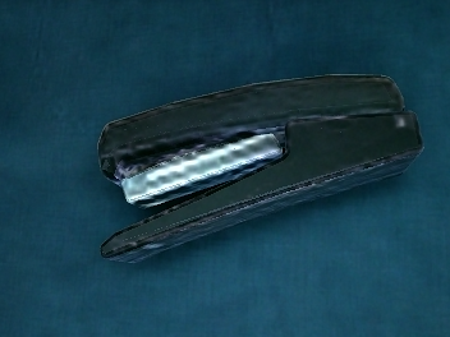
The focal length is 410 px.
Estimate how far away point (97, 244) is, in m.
0.19
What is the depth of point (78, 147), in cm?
20.2
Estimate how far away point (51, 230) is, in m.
0.20
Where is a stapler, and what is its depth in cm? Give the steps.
Location: (230, 142)
Edge pixels: (124, 192), (403, 99)
Span in pixels = √((403 − 124)² + (192 − 99)²) = 294 px
Real span ≈ 10.7 cm
Depth = focal length × real span / span in pixels = 410 × 10.7 / 294 = 14.9 cm
